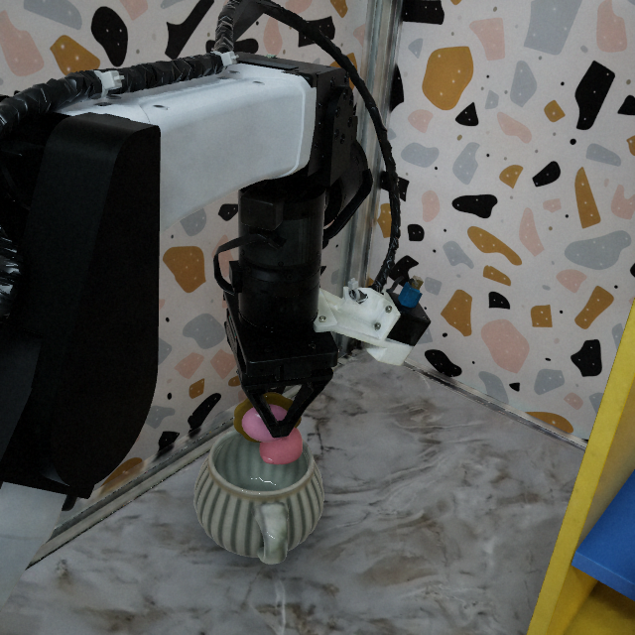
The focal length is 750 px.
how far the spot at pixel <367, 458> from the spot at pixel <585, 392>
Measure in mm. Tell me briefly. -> Estimated: 252 mm.
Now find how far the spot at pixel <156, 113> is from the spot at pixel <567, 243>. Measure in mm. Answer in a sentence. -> They're about 557 mm apart.
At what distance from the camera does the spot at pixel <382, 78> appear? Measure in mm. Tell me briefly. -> 782 mm, roughly.
